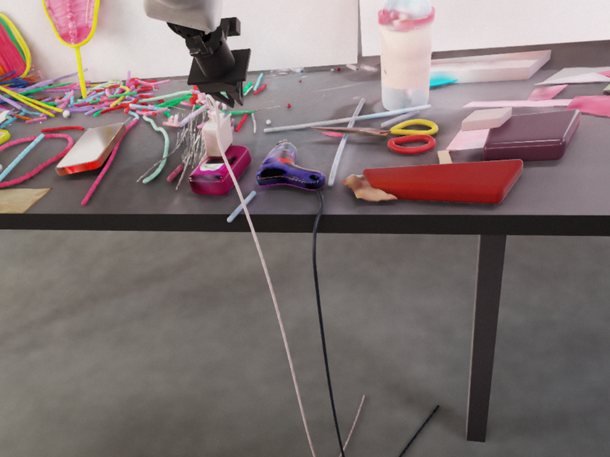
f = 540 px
Input: Measure the red pouch @ [421, 185] to the dark purple block @ [511, 132], straight line. Report lengths in m.
Output: 0.172 meters
Input: Find the depth of the cream cylindrical container @ [414, 63]. Report lengths in m.
Output: 0.897 meters
Input: So is the dark blue cable @ [312, 243] further from the camera than 0.44 meters, would you say? Return a boolean.
Output: true
Input: At what distance from the camera does pixel [232, 130] appear (m)?
Output: 0.970 meters
Input: i need the depth for pixel [494, 199]
Report lengths in m.
Output: 0.689 meters
Input: does the camera sit more than 0.7 meters from pixel [525, 324]
Return a boolean.
Output: true
Input: Of the dark purple block @ [511, 132] and the phone @ [98, 142], which is a longer way from the camera?
Output: the phone
